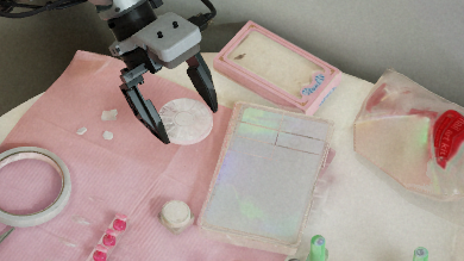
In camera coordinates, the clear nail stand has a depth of 6 feet.
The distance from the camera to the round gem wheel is 6 feet.
